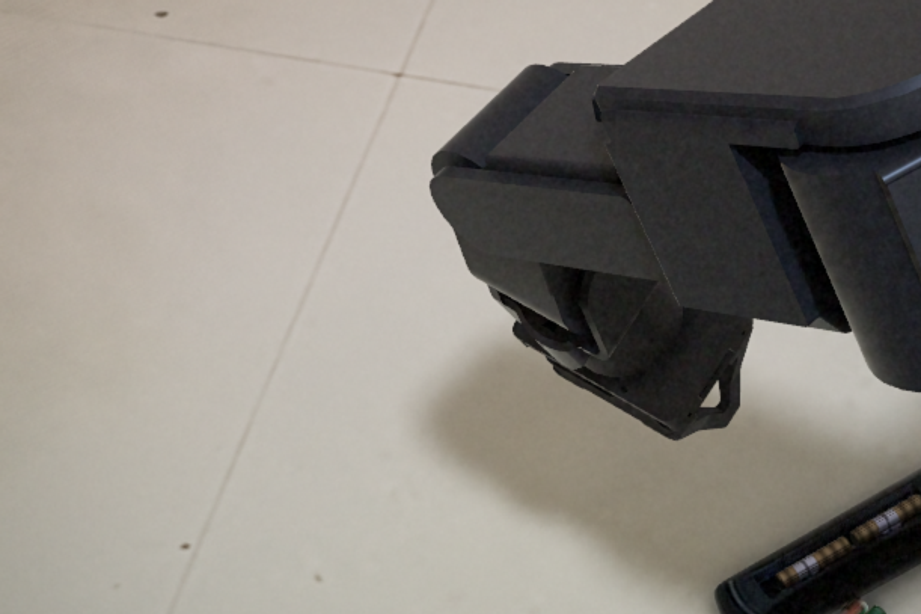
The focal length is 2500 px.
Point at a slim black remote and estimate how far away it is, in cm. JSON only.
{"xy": [834, 577], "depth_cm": 144.7}
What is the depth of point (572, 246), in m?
0.98
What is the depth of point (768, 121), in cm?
82.0
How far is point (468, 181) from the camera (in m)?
1.01
